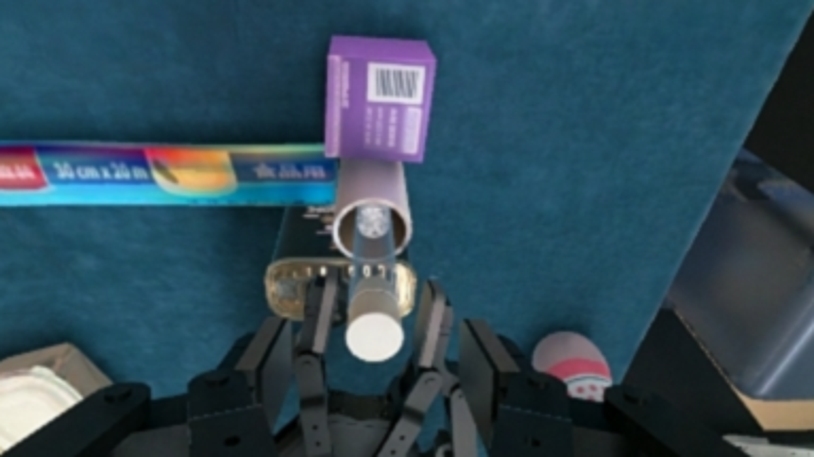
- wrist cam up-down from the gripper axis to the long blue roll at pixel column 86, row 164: 5.1 centimetres up
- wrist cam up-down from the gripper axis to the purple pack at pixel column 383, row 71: 10.7 centimetres up
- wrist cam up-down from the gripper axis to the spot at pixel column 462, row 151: 5.8 centimetres up
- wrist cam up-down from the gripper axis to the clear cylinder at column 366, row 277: 1.1 centimetres up
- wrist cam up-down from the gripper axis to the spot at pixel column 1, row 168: 4.8 centimetres up
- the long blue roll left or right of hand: left
